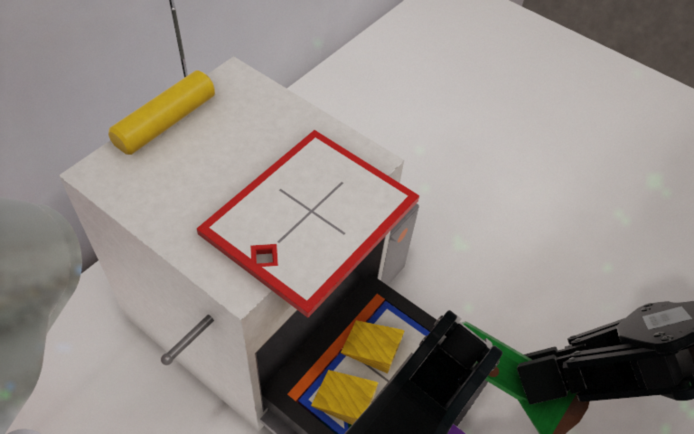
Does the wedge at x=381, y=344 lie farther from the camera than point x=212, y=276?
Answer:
yes
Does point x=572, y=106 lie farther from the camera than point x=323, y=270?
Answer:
yes
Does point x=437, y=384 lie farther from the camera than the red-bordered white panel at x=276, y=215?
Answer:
no
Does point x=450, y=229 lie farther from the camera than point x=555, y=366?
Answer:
yes
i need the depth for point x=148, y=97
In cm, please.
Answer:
52.1 cm
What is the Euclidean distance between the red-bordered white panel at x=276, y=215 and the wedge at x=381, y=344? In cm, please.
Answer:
14.0 cm
